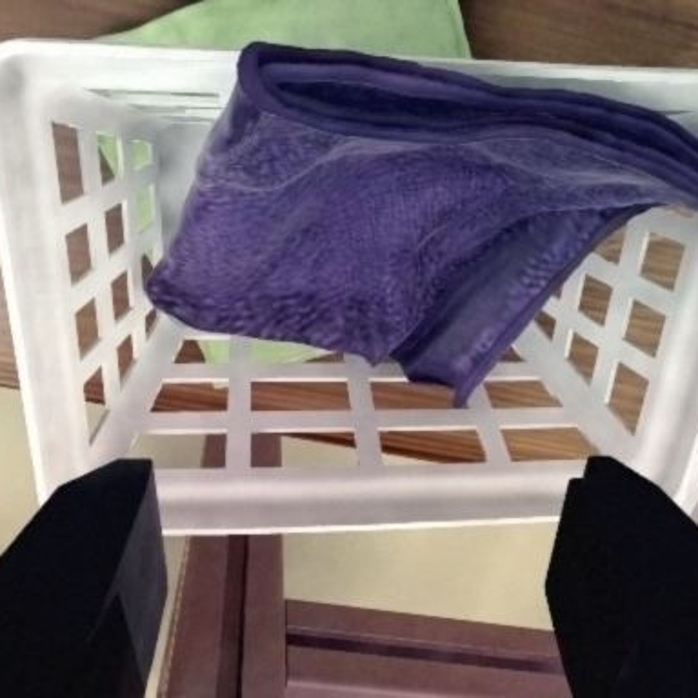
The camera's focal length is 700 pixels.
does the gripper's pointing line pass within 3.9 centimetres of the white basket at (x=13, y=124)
no

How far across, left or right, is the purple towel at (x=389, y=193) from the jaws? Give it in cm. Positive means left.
-1.1

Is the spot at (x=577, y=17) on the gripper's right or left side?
right

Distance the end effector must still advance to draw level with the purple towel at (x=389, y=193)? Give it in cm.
8.4

